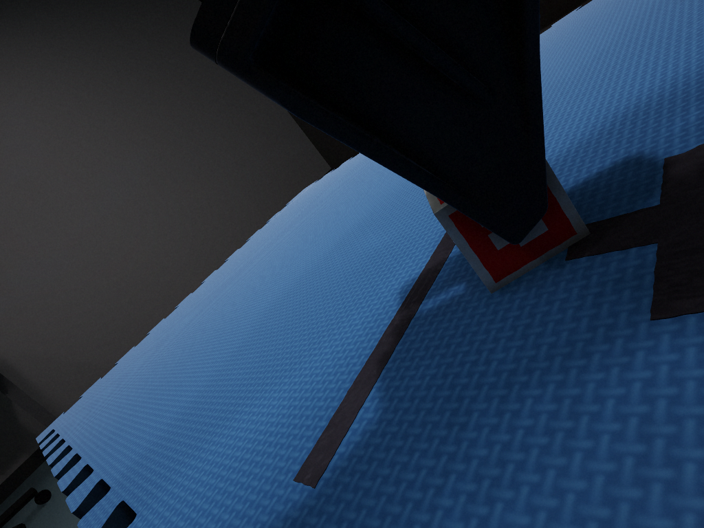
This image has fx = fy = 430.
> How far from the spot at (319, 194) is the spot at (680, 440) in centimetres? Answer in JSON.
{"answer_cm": 57.4}
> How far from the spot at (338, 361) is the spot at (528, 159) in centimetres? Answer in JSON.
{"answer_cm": 10.0}
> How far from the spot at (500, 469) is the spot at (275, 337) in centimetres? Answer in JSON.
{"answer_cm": 16.9}
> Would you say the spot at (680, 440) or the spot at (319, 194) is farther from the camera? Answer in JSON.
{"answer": "spot at (319, 194)"}
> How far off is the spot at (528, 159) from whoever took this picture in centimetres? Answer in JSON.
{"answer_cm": 10.0}
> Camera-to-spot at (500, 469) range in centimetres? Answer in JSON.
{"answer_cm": 8.4}
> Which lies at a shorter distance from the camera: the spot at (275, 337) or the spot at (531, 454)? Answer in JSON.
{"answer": "spot at (531, 454)"}
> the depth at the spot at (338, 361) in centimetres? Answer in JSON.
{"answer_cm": 16.4}
